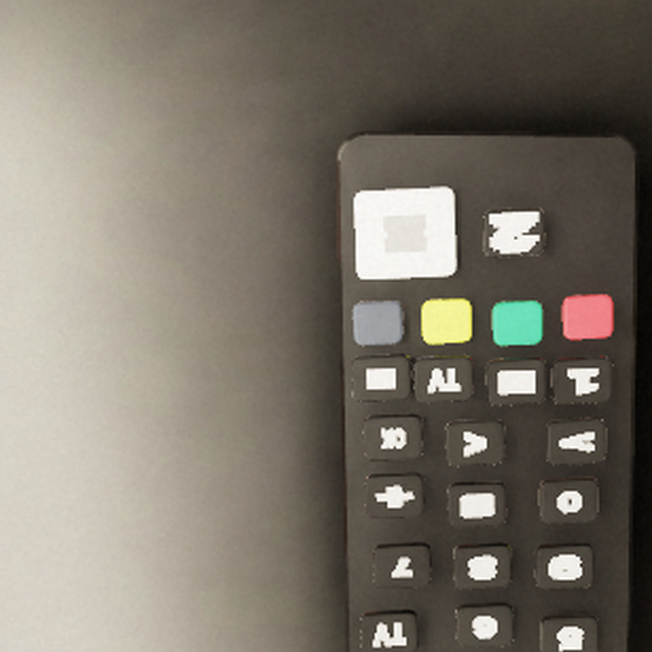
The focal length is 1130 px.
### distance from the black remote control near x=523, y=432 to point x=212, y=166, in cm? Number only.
6.3

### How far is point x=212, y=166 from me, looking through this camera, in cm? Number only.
18.0

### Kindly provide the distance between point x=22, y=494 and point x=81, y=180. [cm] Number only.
5.1

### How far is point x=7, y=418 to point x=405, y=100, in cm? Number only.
8.1

